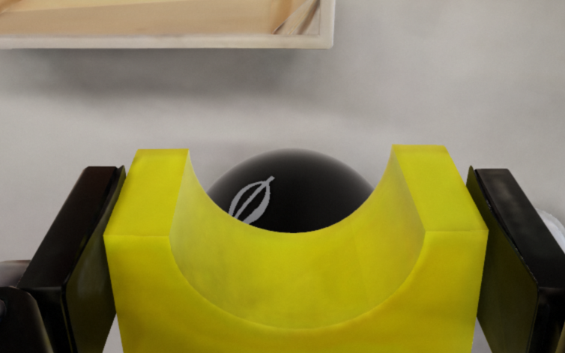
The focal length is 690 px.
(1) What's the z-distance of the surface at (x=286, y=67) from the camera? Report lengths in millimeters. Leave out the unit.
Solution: 284
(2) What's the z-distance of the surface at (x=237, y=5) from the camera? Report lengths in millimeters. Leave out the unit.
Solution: 243
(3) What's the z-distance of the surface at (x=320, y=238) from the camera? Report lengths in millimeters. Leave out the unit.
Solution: 141
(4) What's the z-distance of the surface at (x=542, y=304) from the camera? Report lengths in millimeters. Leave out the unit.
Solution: 92
